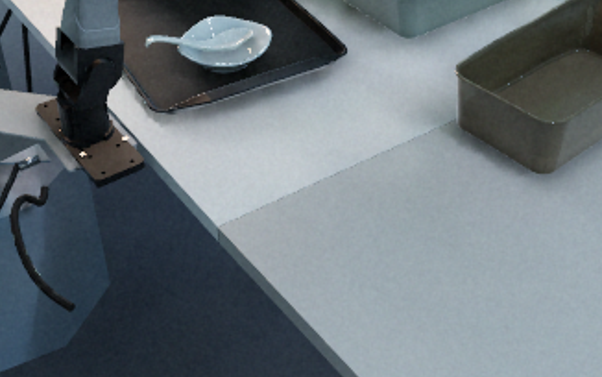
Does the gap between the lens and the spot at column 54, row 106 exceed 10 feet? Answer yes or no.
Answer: no
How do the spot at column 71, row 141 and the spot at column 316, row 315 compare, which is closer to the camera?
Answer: The spot at column 316, row 315 is the nearer one.
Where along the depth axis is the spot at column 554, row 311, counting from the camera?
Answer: That's 3.3 feet.
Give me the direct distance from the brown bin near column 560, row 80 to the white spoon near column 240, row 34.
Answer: About 1.5 feet, straight-line.
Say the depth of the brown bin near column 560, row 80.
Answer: The brown bin near column 560, row 80 sits about 4.4 feet away.
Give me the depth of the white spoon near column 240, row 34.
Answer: The depth is 4.6 feet.
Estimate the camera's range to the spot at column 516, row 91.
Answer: 4.3 feet.
